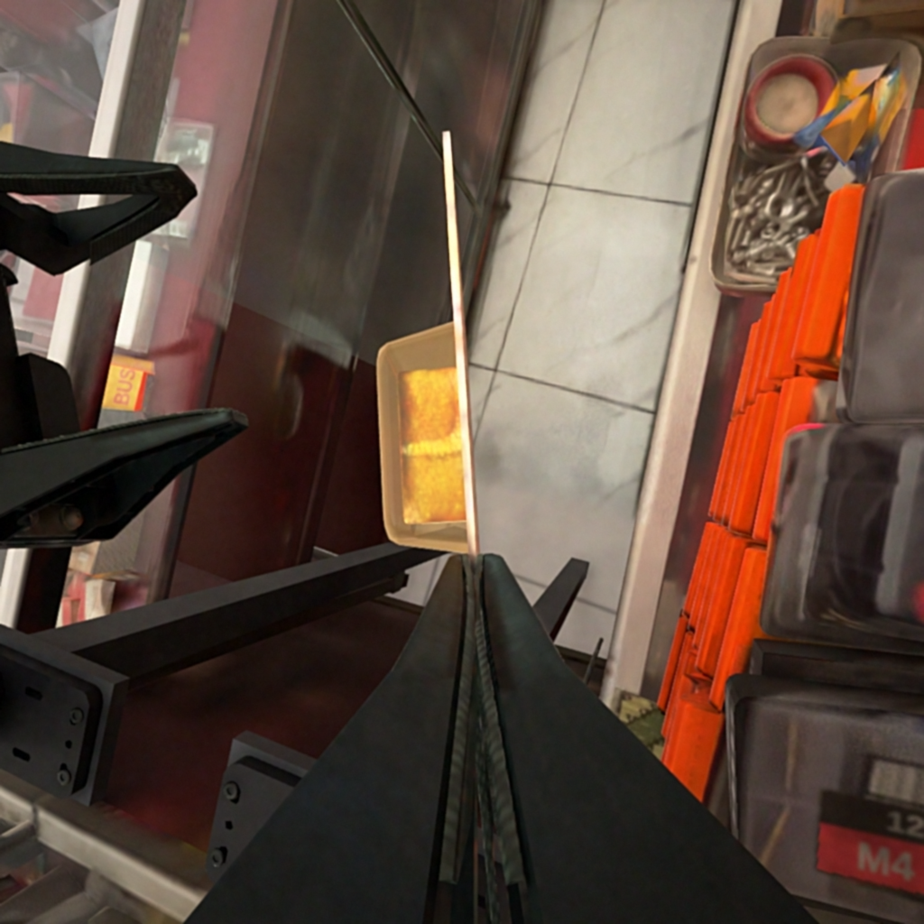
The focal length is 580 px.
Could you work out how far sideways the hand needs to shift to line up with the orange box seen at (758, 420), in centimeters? 14.3 cm right
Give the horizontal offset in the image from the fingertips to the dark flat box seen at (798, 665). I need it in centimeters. 11.8 cm right
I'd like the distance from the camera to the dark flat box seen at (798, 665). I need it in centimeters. About 20.5 cm
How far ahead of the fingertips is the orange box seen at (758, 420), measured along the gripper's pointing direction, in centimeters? About 16.7 cm
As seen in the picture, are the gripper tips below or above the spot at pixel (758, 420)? Below
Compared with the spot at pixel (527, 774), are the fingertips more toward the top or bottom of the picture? Top
